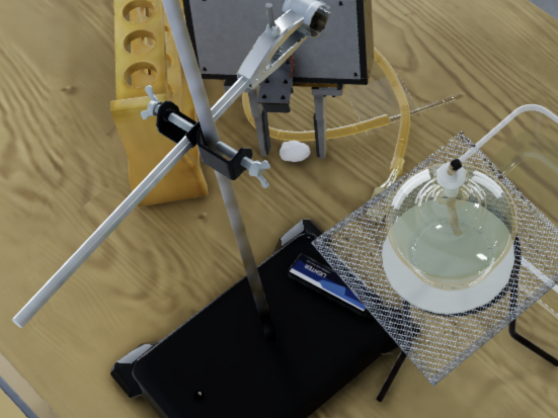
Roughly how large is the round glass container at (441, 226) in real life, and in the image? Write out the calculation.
Physical size ≈ 9.1 cm
Opposite edges: (407, 267), (496, 178)
Size in pixels = √((496 - 407)² + (267 - 178)²) = 126 px
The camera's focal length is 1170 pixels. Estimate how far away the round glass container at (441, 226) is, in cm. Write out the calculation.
Distance = focal length × physical size / size in pixels = 1170 × 9.1 / 126 = 84.5 cm
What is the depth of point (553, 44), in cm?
115.3
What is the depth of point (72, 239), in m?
1.06
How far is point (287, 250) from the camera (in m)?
1.01
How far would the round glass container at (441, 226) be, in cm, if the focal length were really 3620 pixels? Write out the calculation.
Distance = focal length × physical size / size in pixels = 3620 × 9.1 / 126 = 261.4 cm
